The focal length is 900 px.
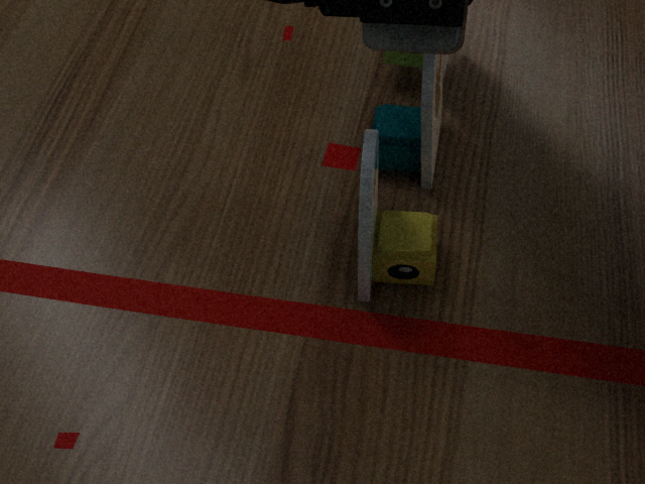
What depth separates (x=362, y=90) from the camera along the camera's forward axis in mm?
561

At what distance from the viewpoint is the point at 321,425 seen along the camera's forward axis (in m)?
0.415

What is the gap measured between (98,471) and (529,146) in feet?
0.973

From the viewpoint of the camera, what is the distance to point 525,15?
1.976 ft

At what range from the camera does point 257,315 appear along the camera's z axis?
17.95 inches

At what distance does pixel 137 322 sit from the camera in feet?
1.497

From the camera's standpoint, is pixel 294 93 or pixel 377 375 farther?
pixel 294 93

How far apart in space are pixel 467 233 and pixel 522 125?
92mm

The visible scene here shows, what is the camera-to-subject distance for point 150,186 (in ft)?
1.694

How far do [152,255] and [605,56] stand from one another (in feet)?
1.019

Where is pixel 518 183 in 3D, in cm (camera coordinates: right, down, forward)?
(11.0, -3.3, 50.6)

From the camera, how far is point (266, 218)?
497 millimetres

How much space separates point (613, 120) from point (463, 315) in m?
0.171

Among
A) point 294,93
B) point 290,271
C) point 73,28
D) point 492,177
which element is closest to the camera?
point 290,271

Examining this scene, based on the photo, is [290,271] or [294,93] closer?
[290,271]

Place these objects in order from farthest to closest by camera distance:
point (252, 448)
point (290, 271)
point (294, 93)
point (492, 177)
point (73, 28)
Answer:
point (73, 28) → point (294, 93) → point (492, 177) → point (290, 271) → point (252, 448)

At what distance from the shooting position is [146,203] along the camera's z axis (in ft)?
1.667

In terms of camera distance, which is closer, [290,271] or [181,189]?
[290,271]

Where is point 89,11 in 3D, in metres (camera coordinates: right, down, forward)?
(-0.162, -0.159, 0.625)

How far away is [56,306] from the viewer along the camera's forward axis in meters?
0.465

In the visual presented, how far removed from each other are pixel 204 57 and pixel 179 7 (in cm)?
5.9

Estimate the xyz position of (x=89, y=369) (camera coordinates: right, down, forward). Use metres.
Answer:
(-0.114, 0.062, 0.439)

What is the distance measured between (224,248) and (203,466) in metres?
0.126
